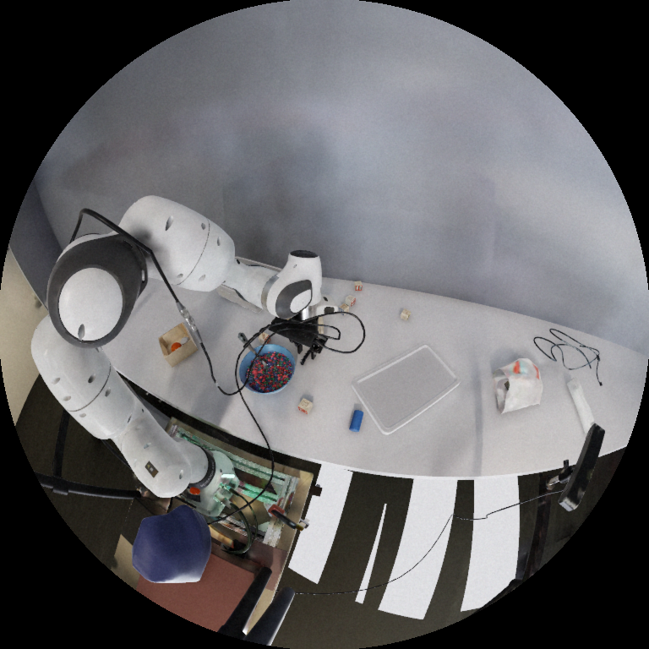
Of the surface at (389, 118) and the white bag at (508, 382), the one in front from the camera's view is the surface at (389, 118).
The direct distance between the white bag at (508, 382) and the translucent container lid at (399, 387) works out to 0.400 m.
From the lens, the open box at (172, 334) is about 0.785 m away.
The depth of the white strip at (571, 383) is 0.517 m.
The distance from the open box at (172, 334) to the surface at (383, 462) is 0.895 m.
The camera's distance to the translucent container lid at (399, 387) comes out to 0.654 m.
